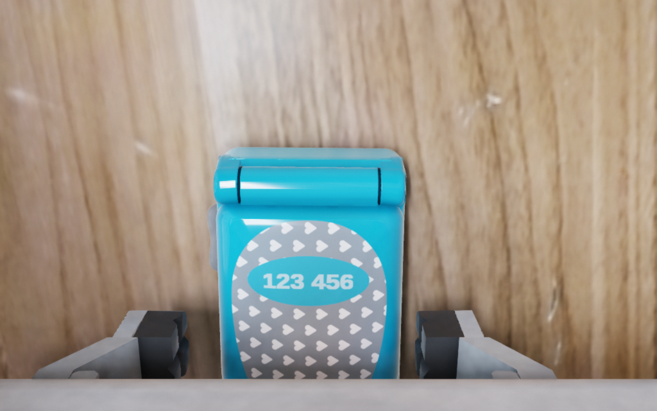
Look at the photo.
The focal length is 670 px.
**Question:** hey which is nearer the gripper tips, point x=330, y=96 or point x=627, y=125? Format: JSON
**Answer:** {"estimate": "point x=330, y=96"}

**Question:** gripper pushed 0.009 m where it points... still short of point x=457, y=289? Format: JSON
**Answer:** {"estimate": true}

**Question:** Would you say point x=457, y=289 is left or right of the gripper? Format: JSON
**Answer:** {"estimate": "right"}

